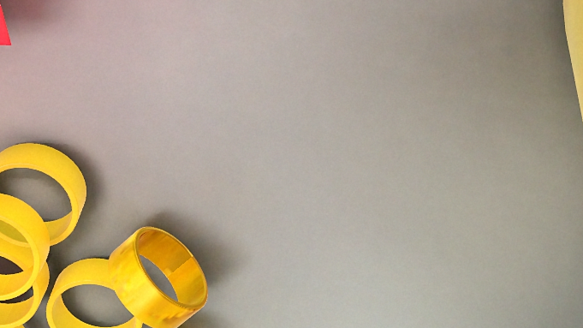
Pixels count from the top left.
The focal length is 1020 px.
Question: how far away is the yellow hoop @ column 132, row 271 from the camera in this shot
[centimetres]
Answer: The depth is 24.0 centimeters.

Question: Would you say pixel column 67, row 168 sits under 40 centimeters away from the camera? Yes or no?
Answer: Yes.

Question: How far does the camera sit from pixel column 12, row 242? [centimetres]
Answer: 25.0 centimeters from the camera.

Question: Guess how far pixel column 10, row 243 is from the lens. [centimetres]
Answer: Close to 25.4 centimeters.

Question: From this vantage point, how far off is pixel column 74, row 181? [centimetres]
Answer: Approximately 24.5 centimeters.

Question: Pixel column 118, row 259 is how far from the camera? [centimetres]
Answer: I'd say 24.4 centimeters.

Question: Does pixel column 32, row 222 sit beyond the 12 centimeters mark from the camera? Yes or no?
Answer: Yes.

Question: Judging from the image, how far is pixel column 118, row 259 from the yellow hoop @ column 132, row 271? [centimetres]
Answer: It comes to 0.6 centimeters.

